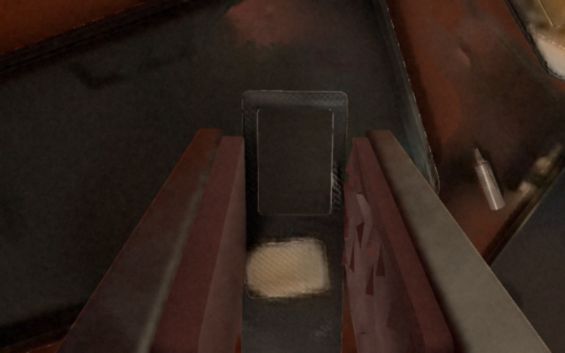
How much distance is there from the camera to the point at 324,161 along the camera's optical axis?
0.151m

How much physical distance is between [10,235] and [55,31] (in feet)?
0.204

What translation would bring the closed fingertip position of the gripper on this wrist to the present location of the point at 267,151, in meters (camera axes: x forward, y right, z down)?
(0.073, -0.006, -0.011)

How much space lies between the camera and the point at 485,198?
0.510ft

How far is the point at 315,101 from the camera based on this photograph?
0.250ft

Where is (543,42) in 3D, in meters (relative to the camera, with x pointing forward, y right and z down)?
(0.122, 0.062, -0.032)

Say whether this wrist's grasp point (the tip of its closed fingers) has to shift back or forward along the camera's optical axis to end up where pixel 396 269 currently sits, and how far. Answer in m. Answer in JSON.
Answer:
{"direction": "back", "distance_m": 0.034}

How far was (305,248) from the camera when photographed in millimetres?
79

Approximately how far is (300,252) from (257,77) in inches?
3.15

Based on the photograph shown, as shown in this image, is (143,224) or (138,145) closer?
(143,224)

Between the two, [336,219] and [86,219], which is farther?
[86,219]

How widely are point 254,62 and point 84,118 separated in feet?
0.172

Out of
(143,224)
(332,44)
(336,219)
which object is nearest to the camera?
(143,224)

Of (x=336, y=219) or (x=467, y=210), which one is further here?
(x=467, y=210)

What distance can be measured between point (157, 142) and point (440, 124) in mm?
84

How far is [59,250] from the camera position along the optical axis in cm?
15.6

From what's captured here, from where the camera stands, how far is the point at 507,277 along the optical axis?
0.517 ft

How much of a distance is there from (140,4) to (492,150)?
0.108m

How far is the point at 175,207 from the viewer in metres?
0.051

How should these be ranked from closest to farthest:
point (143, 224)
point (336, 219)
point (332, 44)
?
point (143, 224) < point (336, 219) < point (332, 44)

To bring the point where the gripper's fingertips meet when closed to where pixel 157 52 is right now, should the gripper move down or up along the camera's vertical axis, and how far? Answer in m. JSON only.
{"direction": "up", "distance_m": 0.039}

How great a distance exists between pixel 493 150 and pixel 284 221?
0.098m

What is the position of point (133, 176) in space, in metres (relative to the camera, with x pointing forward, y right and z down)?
(0.152, -0.044, 0.000)

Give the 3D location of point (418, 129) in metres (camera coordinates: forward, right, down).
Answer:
(0.141, 0.037, -0.013)

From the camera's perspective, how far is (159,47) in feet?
0.481

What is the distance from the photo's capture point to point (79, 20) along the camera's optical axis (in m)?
0.148

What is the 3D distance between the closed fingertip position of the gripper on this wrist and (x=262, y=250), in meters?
0.009
